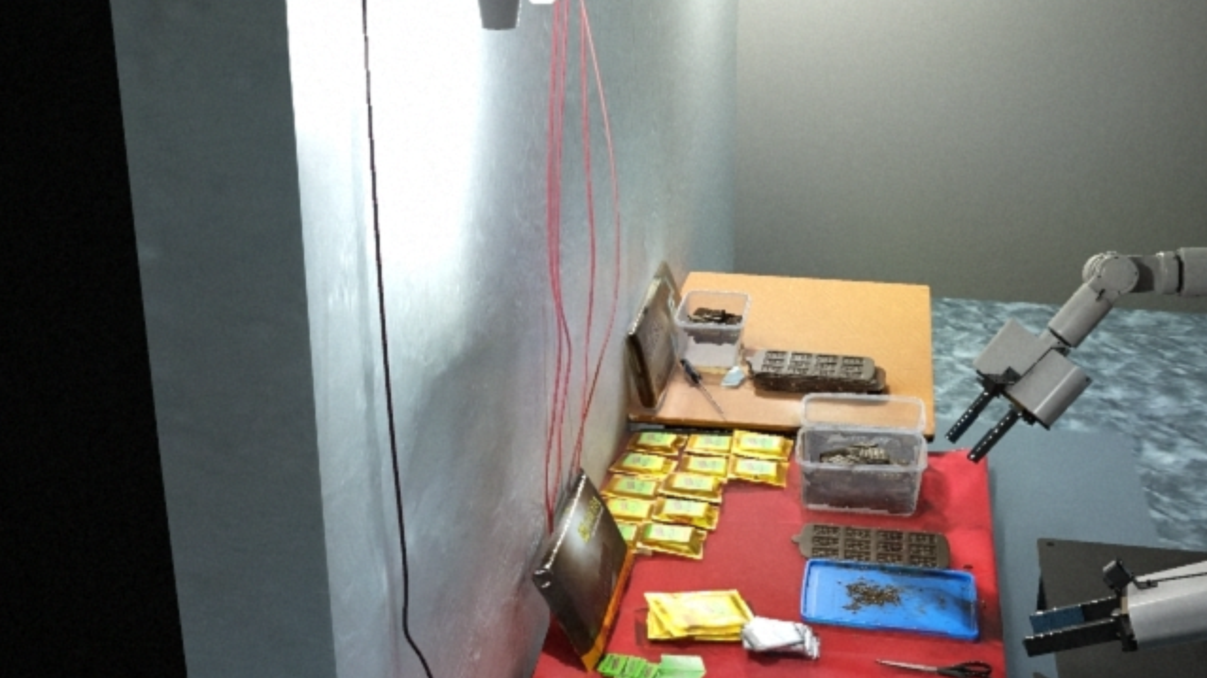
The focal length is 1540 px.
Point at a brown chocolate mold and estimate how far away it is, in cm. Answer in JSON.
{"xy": [892, 552], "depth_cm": 219.1}
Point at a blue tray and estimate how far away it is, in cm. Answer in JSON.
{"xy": [932, 609], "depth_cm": 205.1}
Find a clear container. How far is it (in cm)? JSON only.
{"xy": [888, 497], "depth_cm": 228.4}
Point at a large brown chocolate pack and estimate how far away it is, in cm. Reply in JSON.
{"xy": [588, 561], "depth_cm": 201.3}
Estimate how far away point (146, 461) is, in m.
1.772
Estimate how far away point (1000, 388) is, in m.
2.165
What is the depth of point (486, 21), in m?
1.339
